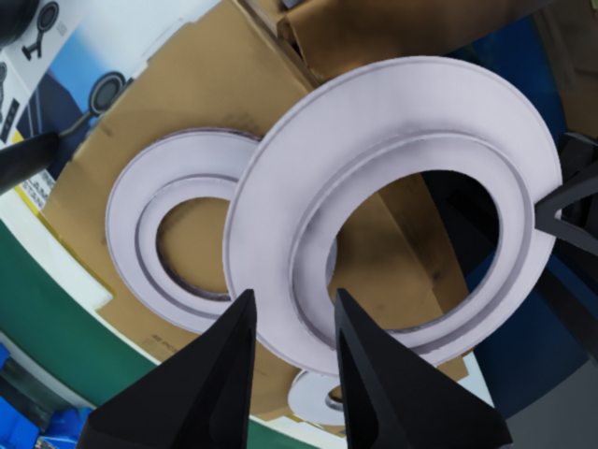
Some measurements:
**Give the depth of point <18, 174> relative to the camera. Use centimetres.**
14.7 cm

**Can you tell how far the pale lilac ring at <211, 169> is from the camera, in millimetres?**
196 mm

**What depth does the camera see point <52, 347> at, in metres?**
0.331 m

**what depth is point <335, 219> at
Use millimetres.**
125 mm

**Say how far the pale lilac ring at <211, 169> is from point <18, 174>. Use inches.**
6.2 in

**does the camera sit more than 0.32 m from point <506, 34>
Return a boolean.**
true

